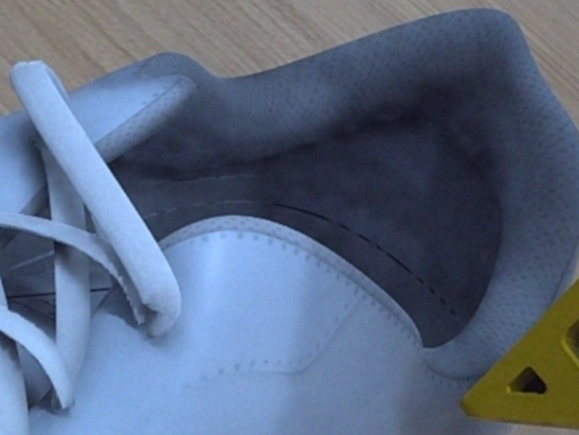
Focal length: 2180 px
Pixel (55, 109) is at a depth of 13 inches.
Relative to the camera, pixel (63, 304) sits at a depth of 12 inches.
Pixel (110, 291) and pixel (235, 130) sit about 3 inches from each other.
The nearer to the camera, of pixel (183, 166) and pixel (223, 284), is pixel (223, 284).
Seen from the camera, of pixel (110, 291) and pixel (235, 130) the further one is pixel (235, 130).
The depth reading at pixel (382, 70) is 16 inches.
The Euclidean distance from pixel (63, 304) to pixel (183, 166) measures 4 inches.
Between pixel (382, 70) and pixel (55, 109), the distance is 4 inches.
